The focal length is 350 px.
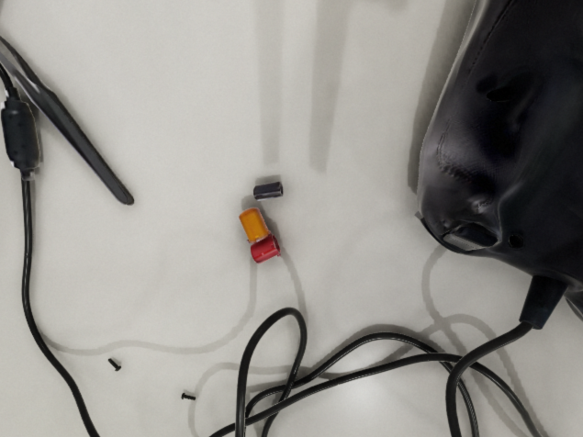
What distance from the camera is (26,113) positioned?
0.558ft

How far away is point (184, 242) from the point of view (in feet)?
0.593

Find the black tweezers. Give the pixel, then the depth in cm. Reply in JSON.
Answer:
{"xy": [41, 100], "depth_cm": 16.7}

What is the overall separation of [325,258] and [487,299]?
8.0cm

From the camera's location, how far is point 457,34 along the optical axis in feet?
0.485

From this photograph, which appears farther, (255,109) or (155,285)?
(155,285)

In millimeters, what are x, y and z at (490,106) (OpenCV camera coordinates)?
(66, -36, 121)

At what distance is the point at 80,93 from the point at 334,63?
123mm

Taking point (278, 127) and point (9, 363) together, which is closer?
point (278, 127)

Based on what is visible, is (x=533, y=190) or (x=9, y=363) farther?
(x=9, y=363)

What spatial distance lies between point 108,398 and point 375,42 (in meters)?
0.248

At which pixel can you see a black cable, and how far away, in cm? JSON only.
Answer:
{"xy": [22, 130], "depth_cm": 16.9}

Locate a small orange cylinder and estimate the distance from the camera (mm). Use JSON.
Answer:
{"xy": [255, 231], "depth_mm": 163}

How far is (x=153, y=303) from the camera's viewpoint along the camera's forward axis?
0.190m

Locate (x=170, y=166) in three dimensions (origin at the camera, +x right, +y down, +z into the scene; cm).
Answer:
(-6.1, -2.5, 17.4)

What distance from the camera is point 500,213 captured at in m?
0.122

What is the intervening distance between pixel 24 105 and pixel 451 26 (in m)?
0.196

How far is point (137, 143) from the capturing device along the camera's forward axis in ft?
0.571

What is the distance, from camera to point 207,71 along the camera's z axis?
0.163 m

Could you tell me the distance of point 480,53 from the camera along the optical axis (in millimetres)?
118

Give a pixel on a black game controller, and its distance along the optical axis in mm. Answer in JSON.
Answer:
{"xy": [533, 156], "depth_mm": 112}
